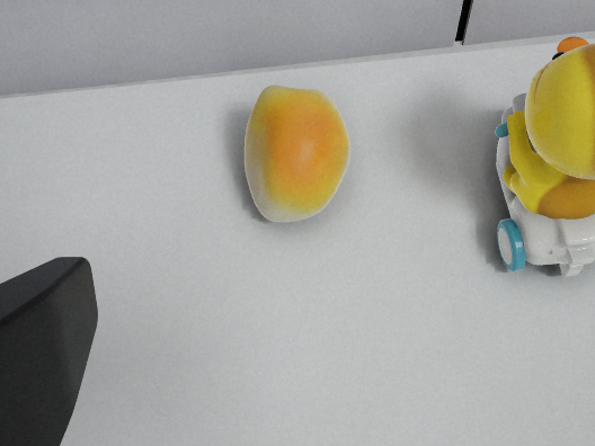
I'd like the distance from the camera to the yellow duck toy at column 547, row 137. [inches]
11.9 in.
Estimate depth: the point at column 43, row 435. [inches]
3.7 in.
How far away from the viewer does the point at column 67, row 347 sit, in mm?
100 mm.
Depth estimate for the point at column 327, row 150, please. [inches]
14.2 in.
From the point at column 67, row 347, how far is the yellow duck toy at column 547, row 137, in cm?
24.2 cm.
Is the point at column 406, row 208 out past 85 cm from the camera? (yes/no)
No.
